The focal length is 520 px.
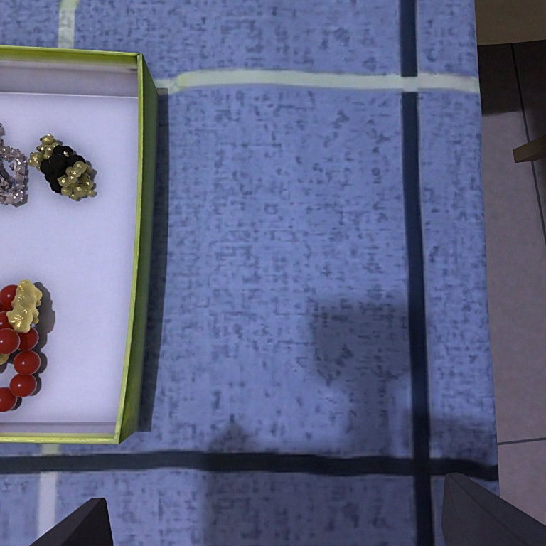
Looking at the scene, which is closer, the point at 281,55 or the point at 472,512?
the point at 472,512

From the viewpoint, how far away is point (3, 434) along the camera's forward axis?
0.197 m

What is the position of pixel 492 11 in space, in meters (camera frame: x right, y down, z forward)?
(0.196, -0.233, 0.463)

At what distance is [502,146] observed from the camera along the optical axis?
742mm

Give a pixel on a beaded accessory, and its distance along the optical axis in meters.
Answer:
(58, 164), 0.223 meters

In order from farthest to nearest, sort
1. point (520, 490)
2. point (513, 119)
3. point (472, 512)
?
point (513, 119) → point (520, 490) → point (472, 512)

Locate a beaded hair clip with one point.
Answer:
[20,167]

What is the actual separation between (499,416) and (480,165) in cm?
55.5

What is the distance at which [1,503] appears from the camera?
22.0cm

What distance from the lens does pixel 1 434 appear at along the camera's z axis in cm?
19.7

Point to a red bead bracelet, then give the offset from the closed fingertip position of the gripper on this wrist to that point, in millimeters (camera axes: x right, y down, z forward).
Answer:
[11, 334], offset (-105, -25, 100)

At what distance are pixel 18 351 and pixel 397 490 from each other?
174mm

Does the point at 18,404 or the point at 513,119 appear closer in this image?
the point at 18,404

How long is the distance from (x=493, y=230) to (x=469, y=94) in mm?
531

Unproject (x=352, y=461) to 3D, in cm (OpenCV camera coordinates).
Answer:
(3.4, 8.0, 22.1)

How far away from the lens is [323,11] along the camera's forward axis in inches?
9.69

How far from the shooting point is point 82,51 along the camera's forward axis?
0.211 meters

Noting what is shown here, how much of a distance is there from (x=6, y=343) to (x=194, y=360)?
75 millimetres

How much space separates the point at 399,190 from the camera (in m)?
0.236

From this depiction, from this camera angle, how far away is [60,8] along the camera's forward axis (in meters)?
0.246
